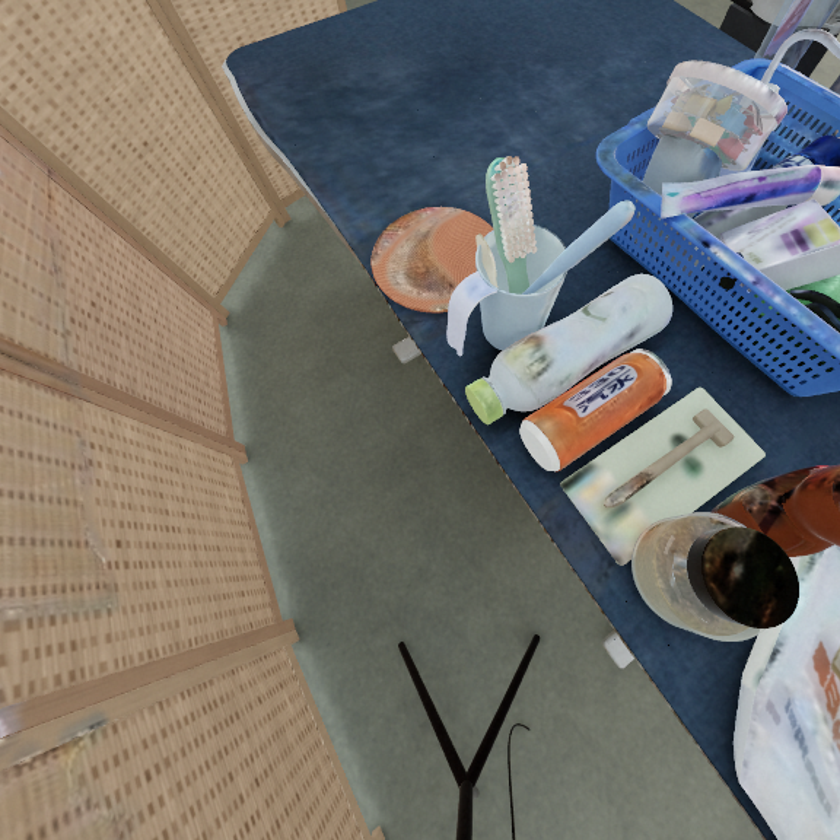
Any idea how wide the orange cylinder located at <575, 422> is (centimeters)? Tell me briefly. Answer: I'd put it at 5.3 cm.
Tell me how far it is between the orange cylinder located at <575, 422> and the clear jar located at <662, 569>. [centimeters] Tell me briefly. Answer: The distance is about 12.6 cm.
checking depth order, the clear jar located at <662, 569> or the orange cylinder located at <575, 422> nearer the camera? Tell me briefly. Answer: The clear jar is the nearer one.
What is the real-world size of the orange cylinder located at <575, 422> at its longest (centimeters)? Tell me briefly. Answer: 14.6 cm, roughly.
